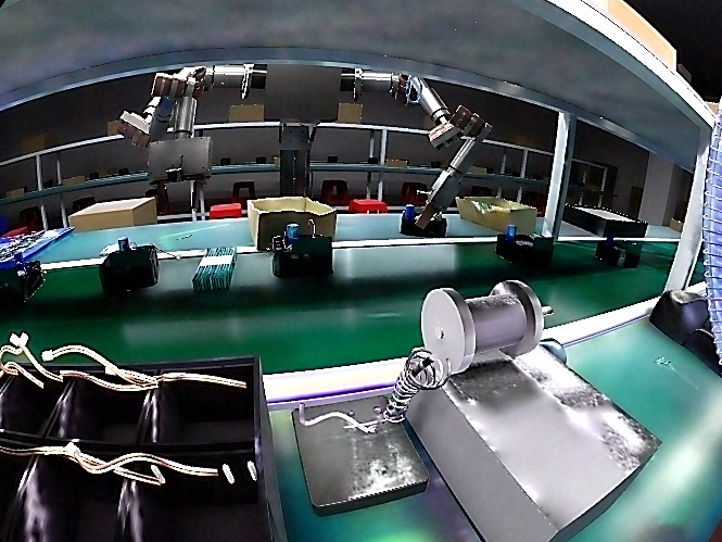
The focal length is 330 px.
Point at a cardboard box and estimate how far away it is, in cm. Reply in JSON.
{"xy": [516, 214], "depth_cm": 98.2}
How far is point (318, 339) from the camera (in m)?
0.400
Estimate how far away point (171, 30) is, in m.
0.333
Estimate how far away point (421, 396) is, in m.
0.255
